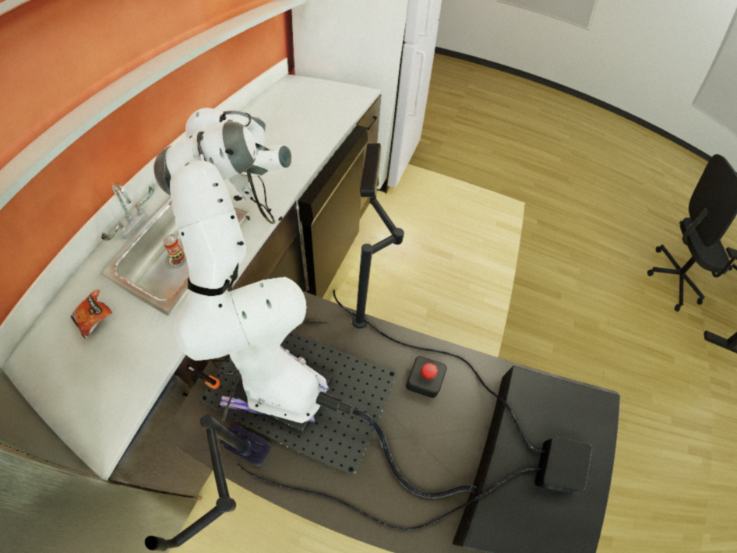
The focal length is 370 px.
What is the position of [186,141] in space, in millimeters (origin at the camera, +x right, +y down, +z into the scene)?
(-349, -256, 619)

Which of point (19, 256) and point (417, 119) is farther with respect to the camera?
point (417, 119)

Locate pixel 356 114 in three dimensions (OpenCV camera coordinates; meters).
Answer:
(-0.054, -0.800, 1.719)

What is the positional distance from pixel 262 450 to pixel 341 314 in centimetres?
45.8

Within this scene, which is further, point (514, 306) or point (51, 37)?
point (514, 306)

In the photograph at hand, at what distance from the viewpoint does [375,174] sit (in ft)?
2.569

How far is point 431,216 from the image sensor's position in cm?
255.3

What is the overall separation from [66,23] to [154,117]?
566 millimetres

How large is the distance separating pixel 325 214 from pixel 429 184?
1.417 meters

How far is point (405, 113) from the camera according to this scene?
2078 millimetres

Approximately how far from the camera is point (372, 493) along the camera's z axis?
0.802 m

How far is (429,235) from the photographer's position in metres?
2.448

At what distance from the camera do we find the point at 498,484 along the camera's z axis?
71.9cm

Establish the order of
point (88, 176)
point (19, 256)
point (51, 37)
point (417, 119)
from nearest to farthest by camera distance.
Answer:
point (51, 37)
point (19, 256)
point (88, 176)
point (417, 119)

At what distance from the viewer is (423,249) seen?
2374mm

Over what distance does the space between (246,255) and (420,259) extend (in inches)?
53.63

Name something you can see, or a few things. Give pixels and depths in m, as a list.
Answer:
- orange chip bag (87, 312): 0.931 m

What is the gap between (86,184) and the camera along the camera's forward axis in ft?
3.319
